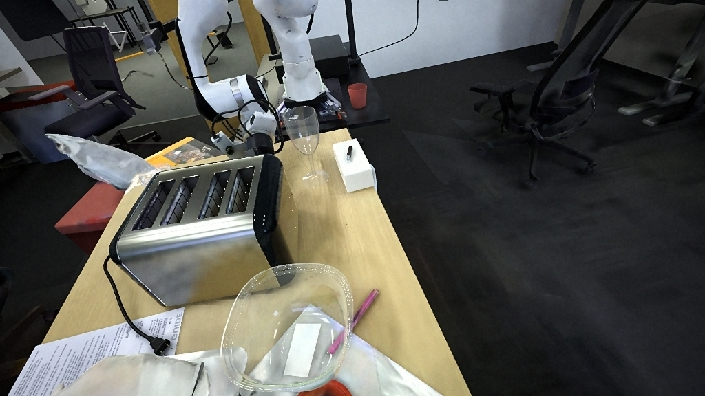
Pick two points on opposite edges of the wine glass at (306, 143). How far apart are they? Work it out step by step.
Physical size ≈ 21.8 cm
Edges: (297, 107), (317, 186)
Size in the image = √((317 − 297)² + (186 − 107)²) = 81 px
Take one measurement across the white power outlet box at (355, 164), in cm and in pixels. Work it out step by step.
Physical size ≈ 8.1 cm
Edges: (339, 170), (367, 160)
Size in the image = √((367 − 339)² + (170 − 160)²) = 30 px
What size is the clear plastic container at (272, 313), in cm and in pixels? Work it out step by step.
Physical size ≈ 19.1 cm
Edges: (225, 327), (353, 327)
Size in the image = 353 − 225 = 128 px
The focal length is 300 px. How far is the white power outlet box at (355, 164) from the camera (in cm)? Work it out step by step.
Distance from the camera = focal length × physical size ÷ size in the image = 300 × 8.1 ÷ 30 = 81.0 cm
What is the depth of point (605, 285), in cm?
129.3
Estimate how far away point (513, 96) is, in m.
1.918
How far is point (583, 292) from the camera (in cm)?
128.2
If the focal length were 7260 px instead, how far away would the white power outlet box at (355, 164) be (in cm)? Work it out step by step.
Distance from the camera = focal length × physical size ÷ size in the image = 7260 × 8.1 ÷ 30 = 1960.2 cm
